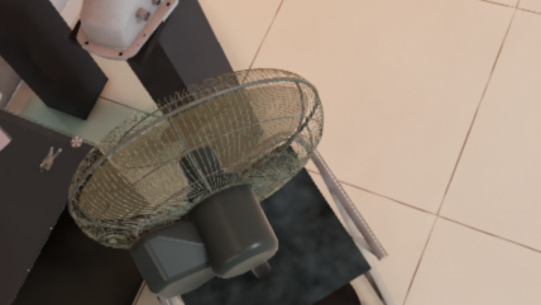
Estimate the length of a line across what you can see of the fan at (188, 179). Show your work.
True size ≈ 39.3 cm
Opposite edges: (147, 287), (229, 72)
Size in pixels = √((229 - 147)² + (287 - 72)²) = 230 px
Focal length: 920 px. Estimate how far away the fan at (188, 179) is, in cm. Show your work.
Depth = focal length × true size / size in pixels = 920 × 39.3 / 230 = 157.2 cm
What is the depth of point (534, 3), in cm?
239.7
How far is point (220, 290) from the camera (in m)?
1.838
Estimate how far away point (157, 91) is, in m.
2.089
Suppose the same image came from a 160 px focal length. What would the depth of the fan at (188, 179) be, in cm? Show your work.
Depth = focal length × true size / size in pixels = 160 × 39.3 / 230 = 27.3 cm
